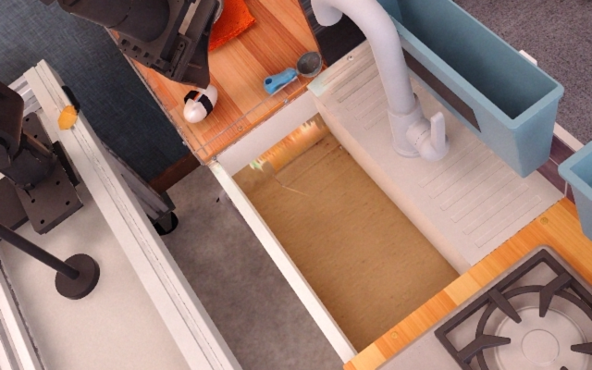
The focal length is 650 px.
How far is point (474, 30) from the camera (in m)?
0.586
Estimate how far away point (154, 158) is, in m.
1.428
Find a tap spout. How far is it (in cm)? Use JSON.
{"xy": [382, 48], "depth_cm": 58.6}
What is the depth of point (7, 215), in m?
0.871
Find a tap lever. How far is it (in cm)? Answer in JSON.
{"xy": [437, 141], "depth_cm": 64.0}
